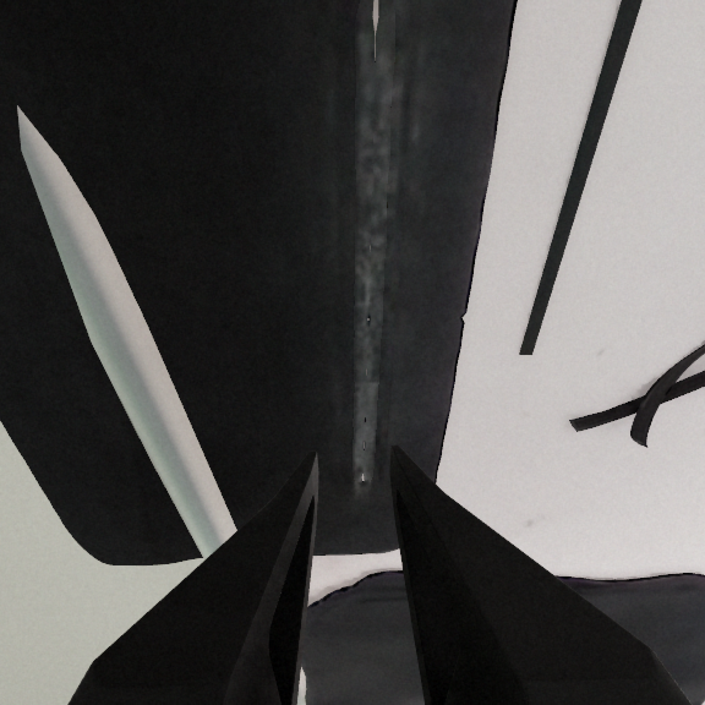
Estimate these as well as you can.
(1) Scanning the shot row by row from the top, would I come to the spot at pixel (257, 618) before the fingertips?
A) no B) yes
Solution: A) no
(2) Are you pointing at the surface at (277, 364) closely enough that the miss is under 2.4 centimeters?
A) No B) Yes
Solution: A) No
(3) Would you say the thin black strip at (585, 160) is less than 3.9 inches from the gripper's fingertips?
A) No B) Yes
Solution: A) No
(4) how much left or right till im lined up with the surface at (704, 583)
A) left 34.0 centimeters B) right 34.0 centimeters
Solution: B) right 34.0 centimeters
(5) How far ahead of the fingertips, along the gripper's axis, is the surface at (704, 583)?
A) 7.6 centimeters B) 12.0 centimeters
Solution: A) 7.6 centimeters
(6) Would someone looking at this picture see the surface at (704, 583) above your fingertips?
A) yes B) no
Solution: B) no
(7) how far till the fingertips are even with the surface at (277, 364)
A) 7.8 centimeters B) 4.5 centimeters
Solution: A) 7.8 centimeters
